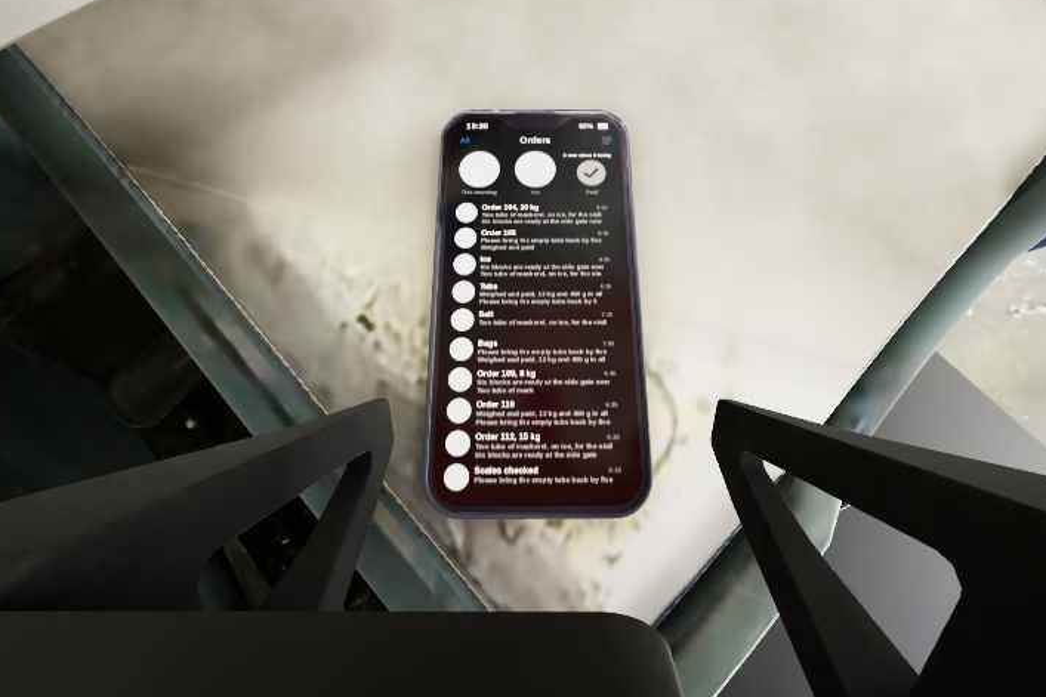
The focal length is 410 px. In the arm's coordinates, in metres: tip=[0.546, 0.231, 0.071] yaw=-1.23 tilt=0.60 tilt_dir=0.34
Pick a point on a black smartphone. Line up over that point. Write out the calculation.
Black smartphone: at (559, 349)
Spot straight below the gripper: (548, 420)
Offset right in the picture ≈ 0.004 m
Offset up in the picture ≈ 0.023 m
Picture right, in the arm's axes = (cos(yaw), sin(yaw)) = (cos(-1.23), sin(-1.23)) = (0.334, -0.942)
Picture up, in the arm's axes = (-sin(yaw), cos(yaw)) = (0.942, 0.334)
Move = offset right × picture right + offset up × picture up = 0.004 × (0.334, -0.942) + 0.023 × (0.942, 0.334) = (0.023, 0.004) m
Target = tip + move = (0.546, 0.231) + (0.023, 0.004) = (0.569, 0.235) m
Distance to move = √(0.023² + 0.004²) = 0.023 m
Already lined up (within 0.02 m)? 0.023 ≥ 0.02, so no
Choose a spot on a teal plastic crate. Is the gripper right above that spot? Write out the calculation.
Teal plastic crate: at (51, 120)
Spot straight below the gripper: (548, 420)
Offset right in the picture ≈ -0.196 m
Offset up in the picture ≈ 0.114 m
Picture right, in the arm's axes = (cos(yaw), sin(yaw)) = (cos(-1.23), sin(-1.23)) = (0.334, -0.942)
Picture up, in the arm's axes = (-sin(yaw), cos(yaw)) = (0.942, 0.334)
Move = offset right × picture right + offset up × picture up = -0.196 × (0.334, -0.942) + 0.114 × (0.942, 0.334) = (0.042, 0.223) m
Target = tip + move = (0.546, 0.231) + (0.042, 0.223) = (0.588, 0.454) m
Distance to move = √(0.042² + 0.223²) = 0.227 m
Lined up (within 0.02 m)? 0.227 ≥ 0.02, so no
